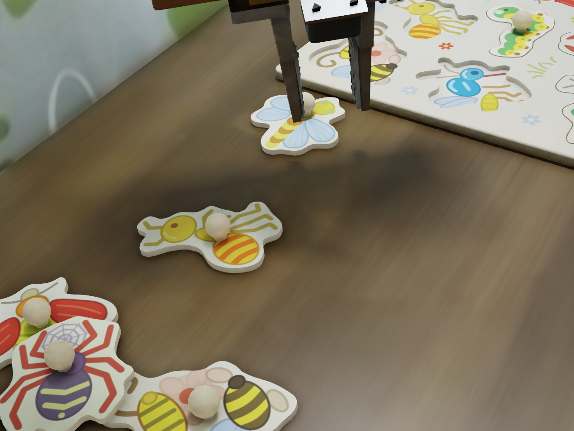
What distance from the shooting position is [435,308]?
35.2 centimetres

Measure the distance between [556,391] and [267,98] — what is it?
264 mm

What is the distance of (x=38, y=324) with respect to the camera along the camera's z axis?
359 millimetres

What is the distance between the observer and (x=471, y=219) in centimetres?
39.4

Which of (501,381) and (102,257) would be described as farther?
(102,257)

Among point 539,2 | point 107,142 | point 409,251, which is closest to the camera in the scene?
point 409,251

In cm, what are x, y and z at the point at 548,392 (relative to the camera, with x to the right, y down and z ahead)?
(10.3, 6.9, 31.2)

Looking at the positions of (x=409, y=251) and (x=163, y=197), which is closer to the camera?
(x=409, y=251)

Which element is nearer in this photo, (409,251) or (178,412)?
(178,412)

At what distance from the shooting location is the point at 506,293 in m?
0.35

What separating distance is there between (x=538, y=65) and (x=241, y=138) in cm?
18.6

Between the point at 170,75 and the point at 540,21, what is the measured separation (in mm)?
249

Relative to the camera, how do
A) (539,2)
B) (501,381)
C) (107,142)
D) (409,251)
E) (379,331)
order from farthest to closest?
(539,2) > (107,142) > (409,251) > (379,331) > (501,381)

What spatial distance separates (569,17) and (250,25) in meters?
0.22

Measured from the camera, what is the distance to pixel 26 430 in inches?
12.45

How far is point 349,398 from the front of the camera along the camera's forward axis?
32.0 centimetres

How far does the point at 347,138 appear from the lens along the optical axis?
1.505ft

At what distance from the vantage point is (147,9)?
0.54 m

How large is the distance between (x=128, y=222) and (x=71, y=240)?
0.100 ft

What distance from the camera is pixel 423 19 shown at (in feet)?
1.81

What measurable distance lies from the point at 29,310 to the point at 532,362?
218 millimetres

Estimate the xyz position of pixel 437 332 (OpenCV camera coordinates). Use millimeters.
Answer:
(64, 50, 341)

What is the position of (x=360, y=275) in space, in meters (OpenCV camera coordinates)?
(0.035, 0.028, 0.373)
